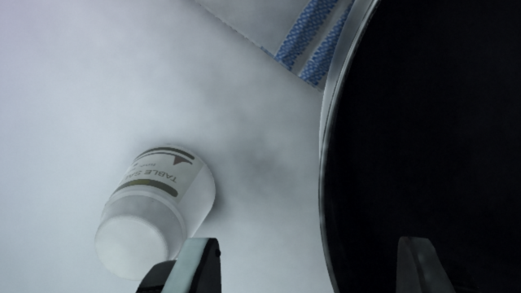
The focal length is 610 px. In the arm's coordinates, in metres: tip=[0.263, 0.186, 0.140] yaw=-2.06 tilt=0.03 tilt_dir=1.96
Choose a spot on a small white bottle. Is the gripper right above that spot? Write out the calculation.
Small white bottle: at (177, 183)
Going straight down, the gripper lands at: (316, 103)
Error right in the picture: about -0.060 m
Error up in the picture: about -0.027 m
Picture right, in the arm's axes = (cos(yaw), sin(yaw)) = (cos(-2.06), sin(-2.06)) = (-0.470, -0.883)
Picture up, in the arm's axes = (-sin(yaw), cos(yaw)) = (0.883, -0.470)
Move = error right * picture right + error up * picture up = -0.060 * (-0.470, -0.883) + (-0.027) * (0.883, -0.470) = (0.004, 0.066) m
Goal = tip + move = (0.263, 0.186) + (0.004, 0.066) = (0.267, 0.252) m
Distance to move = sqrt(0.004^2 + 0.066^2) = 0.066 m
Lined up (within 0.02 m)? 0.066 >= 0.02, so no
